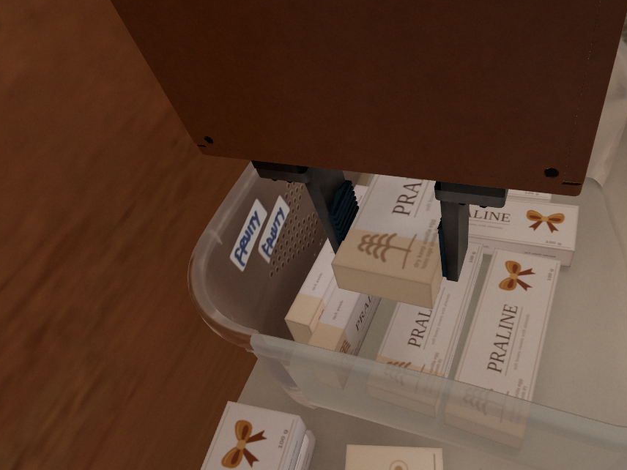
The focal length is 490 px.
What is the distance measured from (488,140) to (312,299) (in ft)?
0.799

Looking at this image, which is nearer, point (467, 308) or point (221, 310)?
point (221, 310)

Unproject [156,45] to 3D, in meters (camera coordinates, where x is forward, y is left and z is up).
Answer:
(0.183, 0.057, 0.069)

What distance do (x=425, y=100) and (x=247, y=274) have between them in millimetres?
229

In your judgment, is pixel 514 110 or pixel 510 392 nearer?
pixel 514 110

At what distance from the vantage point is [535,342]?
35.1 centimetres

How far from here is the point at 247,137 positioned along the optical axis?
0.206 meters

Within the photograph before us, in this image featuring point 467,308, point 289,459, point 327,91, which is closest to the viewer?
point 327,91

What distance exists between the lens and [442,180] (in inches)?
7.15

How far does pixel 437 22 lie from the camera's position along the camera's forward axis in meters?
0.134

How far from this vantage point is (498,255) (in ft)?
1.338

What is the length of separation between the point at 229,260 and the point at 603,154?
0.357m

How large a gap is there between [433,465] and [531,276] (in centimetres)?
19.4

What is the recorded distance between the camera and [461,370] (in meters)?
0.349

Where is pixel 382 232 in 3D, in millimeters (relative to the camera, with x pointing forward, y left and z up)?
(259, -36, 1)

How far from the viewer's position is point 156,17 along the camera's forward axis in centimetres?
17.2

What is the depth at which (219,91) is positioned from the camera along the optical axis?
0.623ft
